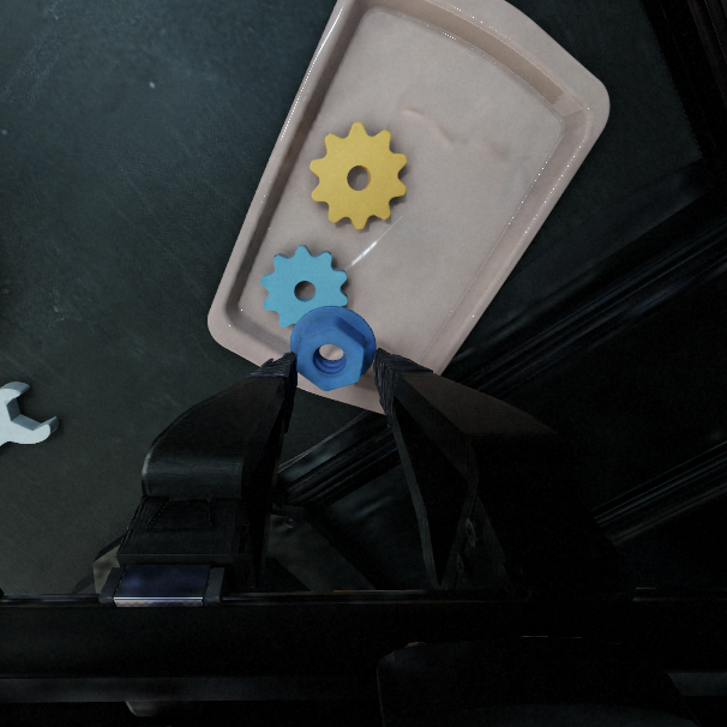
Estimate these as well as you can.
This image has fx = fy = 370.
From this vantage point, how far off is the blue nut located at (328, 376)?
13.8cm
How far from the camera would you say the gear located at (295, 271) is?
20.1cm
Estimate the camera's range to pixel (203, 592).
6.0cm
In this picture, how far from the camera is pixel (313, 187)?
18.9cm
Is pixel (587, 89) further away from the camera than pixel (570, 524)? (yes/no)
yes
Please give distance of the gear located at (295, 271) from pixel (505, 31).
15.5cm
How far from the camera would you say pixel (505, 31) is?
16.2cm
